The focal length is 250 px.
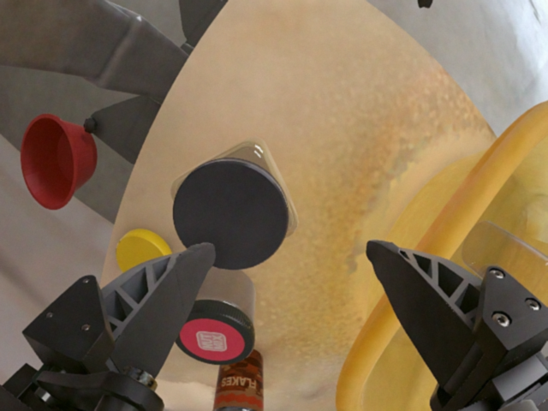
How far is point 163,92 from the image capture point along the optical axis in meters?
0.454

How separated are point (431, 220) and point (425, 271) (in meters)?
0.106

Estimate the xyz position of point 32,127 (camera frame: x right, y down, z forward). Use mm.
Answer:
(-990, -322, 632)

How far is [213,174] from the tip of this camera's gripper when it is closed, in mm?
64

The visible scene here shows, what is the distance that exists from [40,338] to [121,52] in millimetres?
354

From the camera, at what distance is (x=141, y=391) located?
2.3cm

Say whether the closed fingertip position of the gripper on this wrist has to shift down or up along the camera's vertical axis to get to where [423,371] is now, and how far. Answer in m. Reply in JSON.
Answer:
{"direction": "down", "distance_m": 0.250}

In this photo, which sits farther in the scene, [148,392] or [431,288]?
[431,288]

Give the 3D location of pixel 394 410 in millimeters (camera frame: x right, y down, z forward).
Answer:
(168, 286, 231)

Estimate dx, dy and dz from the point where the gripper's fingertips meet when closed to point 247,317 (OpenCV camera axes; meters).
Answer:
(-0.030, 0.074, 0.091)

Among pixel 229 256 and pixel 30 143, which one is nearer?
pixel 229 256

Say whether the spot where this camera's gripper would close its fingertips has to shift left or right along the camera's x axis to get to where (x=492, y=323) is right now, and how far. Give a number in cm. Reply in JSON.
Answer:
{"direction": "right", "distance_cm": 4.2}

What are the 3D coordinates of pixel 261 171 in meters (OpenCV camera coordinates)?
(-0.007, -0.019, 0.138)

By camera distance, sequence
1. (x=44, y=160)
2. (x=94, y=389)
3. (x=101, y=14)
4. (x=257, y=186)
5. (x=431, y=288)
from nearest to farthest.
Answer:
(x=94, y=389) < (x=431, y=288) < (x=257, y=186) < (x=101, y=14) < (x=44, y=160)

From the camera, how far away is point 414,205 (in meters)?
0.226

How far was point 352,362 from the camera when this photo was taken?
0.472ft

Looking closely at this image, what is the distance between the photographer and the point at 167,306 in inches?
2.92

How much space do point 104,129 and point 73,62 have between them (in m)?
0.772

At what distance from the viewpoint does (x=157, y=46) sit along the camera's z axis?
12.25 inches

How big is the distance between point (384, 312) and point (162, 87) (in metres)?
0.525

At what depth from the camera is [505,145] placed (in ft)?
0.318

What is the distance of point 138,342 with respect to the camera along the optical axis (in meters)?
0.054

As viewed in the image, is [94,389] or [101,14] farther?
[101,14]

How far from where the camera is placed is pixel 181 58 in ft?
1.365

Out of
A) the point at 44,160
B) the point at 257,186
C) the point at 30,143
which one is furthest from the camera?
the point at 44,160

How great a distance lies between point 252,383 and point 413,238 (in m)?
0.256

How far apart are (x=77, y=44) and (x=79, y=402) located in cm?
31.6
